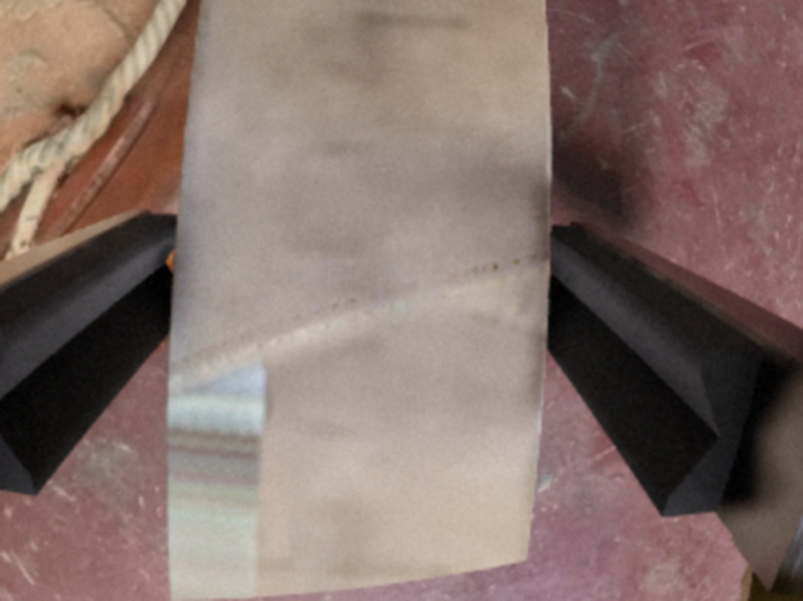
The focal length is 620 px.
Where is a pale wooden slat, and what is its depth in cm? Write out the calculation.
Location: (324, 273)
Opposite edges: (186, 110), (550, 121)
Size in pixels = √((550 − 186)² + (121 − 110)²) = 364 px
True size ≈ 6.9 cm
Depth = focal length × true size ÷ size in pixels = 620 × 6.9 ÷ 364 = 11.8 cm
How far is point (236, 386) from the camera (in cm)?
10.7
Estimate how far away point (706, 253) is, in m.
0.268
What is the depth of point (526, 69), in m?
0.109
